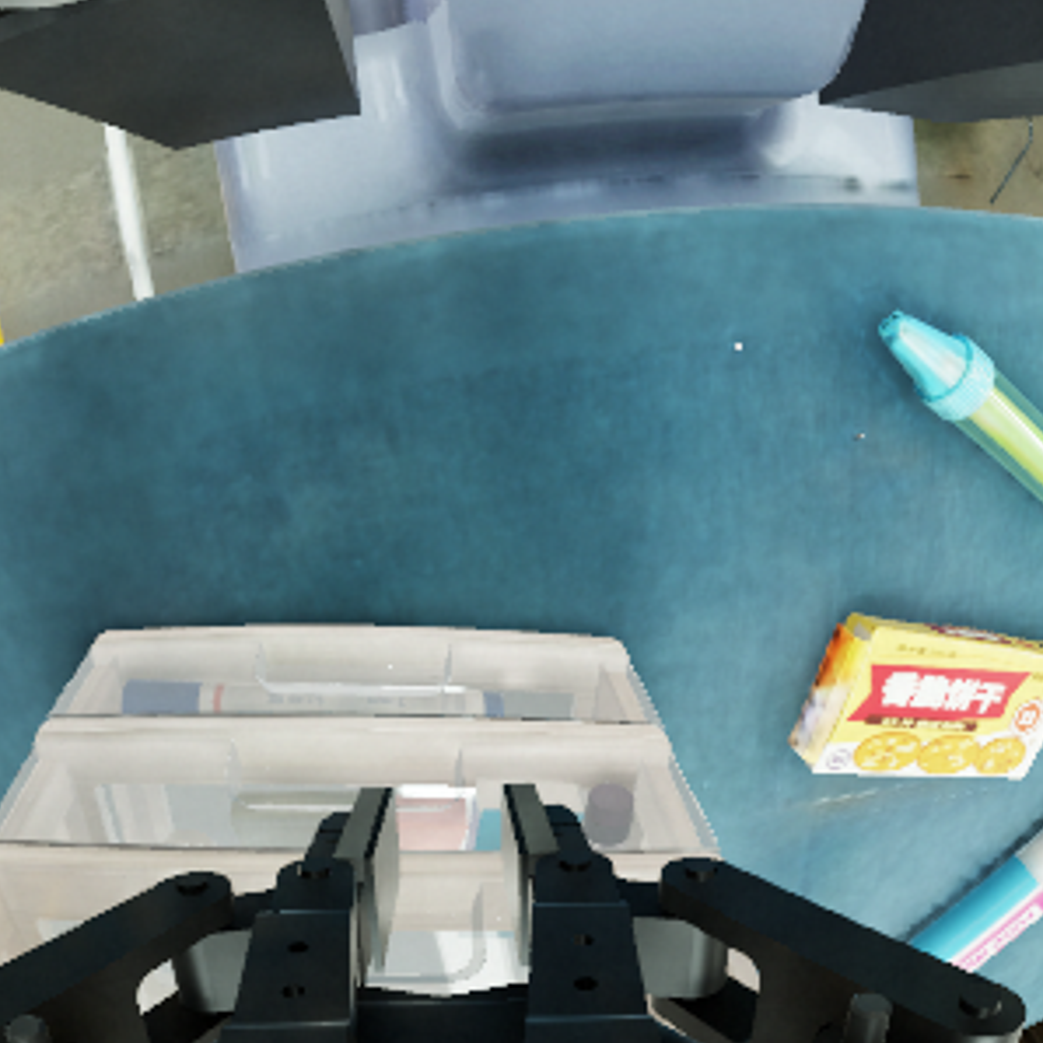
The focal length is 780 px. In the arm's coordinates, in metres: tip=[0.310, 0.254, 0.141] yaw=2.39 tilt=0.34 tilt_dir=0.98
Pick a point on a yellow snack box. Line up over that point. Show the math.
Yellow snack box: at (911, 677)
Going straight down, the gripper lands at: (424, 555)
Error right in the image ≈ 0.208 m
Error up in the image ≈ -0.055 m
Image right, in the arm's axes = (cos(yaw), sin(yaw)) = (cos(2.39), sin(2.39)) = (-0.731, 0.683)
Image up, in the arm's axes = (-sin(yaw), cos(yaw)) = (-0.683, -0.731)
Move = error right × image right + error up × image up = 0.208 × (-0.731, 0.683) + (-0.055) × (-0.683, -0.731) = (-0.114, 0.182) m
New position = tip + move = (0.310, 0.254) + (-0.114, 0.182) = (0.196, 0.436) m
Distance to move = √((-0.114)² + 0.182²) = 0.215 m
Already lined up (within 0.02 m)? 0.215 ≥ 0.02, so no
